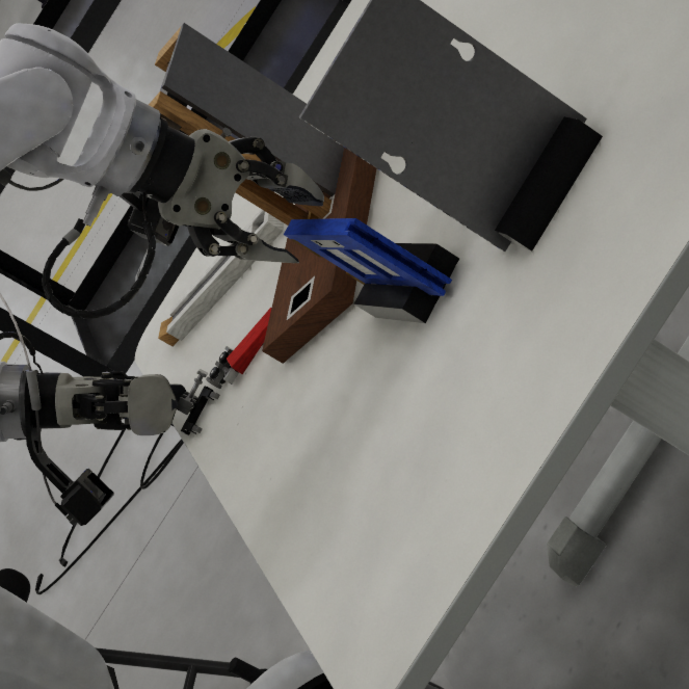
Operator: In this picture, how far from the camera is the grey panel seen at (378, 91) (feet)? A rough figure will do. Digits only.
Robot: 4
Operator: The spot at pixel (362, 444) or the grey black mechanism seen at (215, 377), farther from camera?
Robot: grey black mechanism seen at (215, 377)
Operator: Between the grey panel seen at (378, 91) and the wood-grain post seen at (210, 279), how far is it (feet)? A rough figure will do. Digits only.
Robot: 2
Operator: Depth reading at the door seen at (353, 247) (feet)? A rough figure will do. Digits only.
Robot: 4
Operator: Could you estimate how far the spot at pixel (400, 166) is from the camera (feet)? A rough figure will do. Digits only.
Robot: 5
